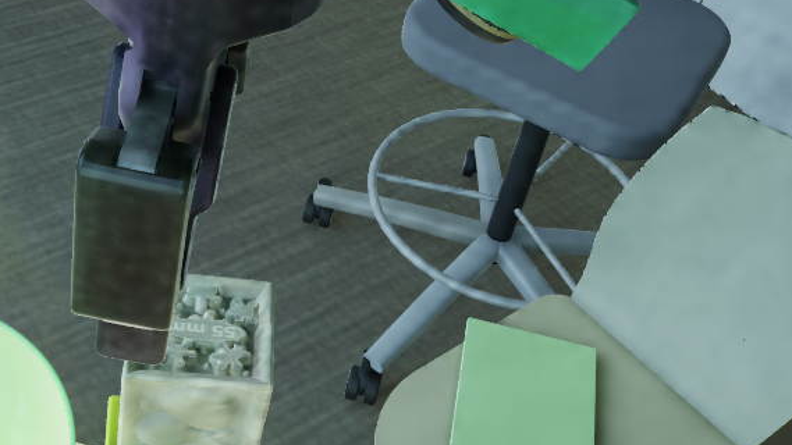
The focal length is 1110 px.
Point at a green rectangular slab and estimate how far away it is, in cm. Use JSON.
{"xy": [522, 426], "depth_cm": 133.1}
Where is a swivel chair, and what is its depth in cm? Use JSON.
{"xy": [514, 77], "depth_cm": 154.7}
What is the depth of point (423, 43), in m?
1.589
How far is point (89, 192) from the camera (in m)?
0.268
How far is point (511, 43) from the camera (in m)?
1.608
